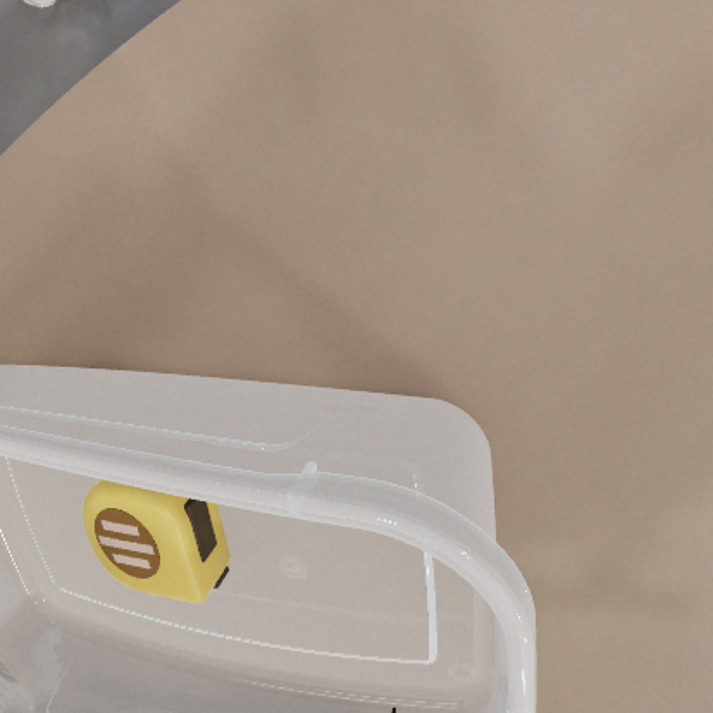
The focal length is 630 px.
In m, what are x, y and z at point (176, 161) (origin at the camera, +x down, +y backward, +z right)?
(-0.073, -0.232, -0.072)

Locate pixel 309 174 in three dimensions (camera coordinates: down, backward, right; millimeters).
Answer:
(-63, -218, -18)

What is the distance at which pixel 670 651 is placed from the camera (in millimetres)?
243

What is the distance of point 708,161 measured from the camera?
17.5 centimetres

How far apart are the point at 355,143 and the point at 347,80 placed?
0.023m

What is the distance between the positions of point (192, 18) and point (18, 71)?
1408 mm

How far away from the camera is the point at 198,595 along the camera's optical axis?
0.254 metres

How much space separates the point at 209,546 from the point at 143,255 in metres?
0.122

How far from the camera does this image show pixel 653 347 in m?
0.201

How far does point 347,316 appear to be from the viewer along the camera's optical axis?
0.758 feet

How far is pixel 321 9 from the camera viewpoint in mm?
197

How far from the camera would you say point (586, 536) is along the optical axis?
23.4 cm

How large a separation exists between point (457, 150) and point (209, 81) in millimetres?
98

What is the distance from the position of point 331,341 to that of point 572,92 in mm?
123

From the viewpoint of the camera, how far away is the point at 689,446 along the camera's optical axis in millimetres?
209

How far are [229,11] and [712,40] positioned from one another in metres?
0.169

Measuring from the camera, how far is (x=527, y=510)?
237 mm

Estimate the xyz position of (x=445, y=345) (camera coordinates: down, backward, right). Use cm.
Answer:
(-0.4, -22.4, 3.2)
